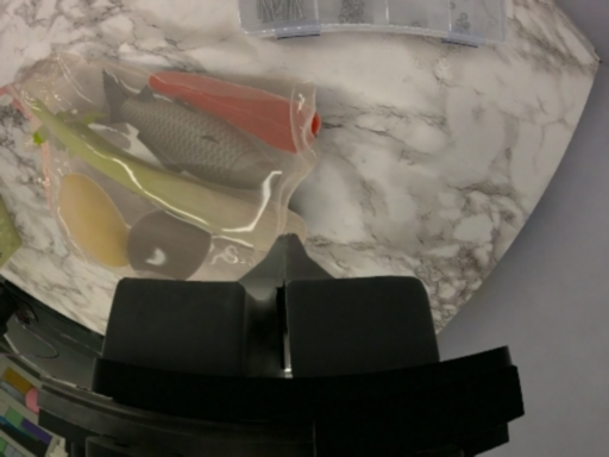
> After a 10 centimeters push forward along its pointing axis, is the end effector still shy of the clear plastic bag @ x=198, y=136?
no
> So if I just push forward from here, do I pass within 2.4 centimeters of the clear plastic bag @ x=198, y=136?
no
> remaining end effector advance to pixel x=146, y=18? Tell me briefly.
Approximately 18.0 centimeters.
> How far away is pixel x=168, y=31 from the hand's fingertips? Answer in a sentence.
Pixel x=168, y=31 is 21.2 centimeters away.
